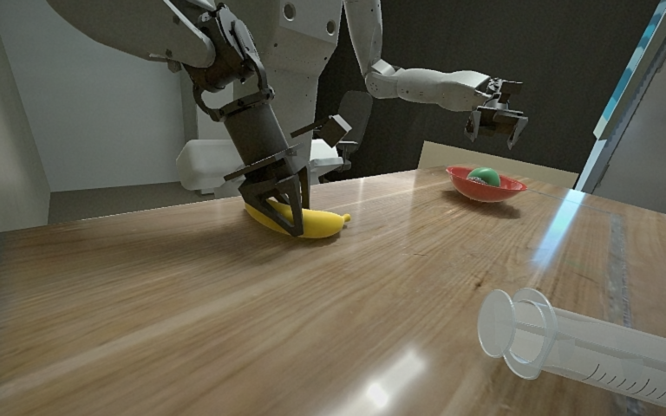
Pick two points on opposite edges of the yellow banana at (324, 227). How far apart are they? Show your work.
Real size ≈ 3.4 cm
Opposite edges: (323, 237), (326, 211)
Size in pixels = √((326 − 323)² + (237 − 211)²) = 26 px
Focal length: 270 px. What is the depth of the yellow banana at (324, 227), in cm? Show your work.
Distance = focal length × real size / size in pixels = 270 × 3.4 / 26 = 35.3 cm
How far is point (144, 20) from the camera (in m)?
0.244
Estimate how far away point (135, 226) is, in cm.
32.0
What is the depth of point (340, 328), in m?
0.222
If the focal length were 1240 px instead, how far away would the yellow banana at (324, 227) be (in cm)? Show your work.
Distance = focal length × real size / size in pixels = 1240 × 3.4 / 26 = 162.2 cm
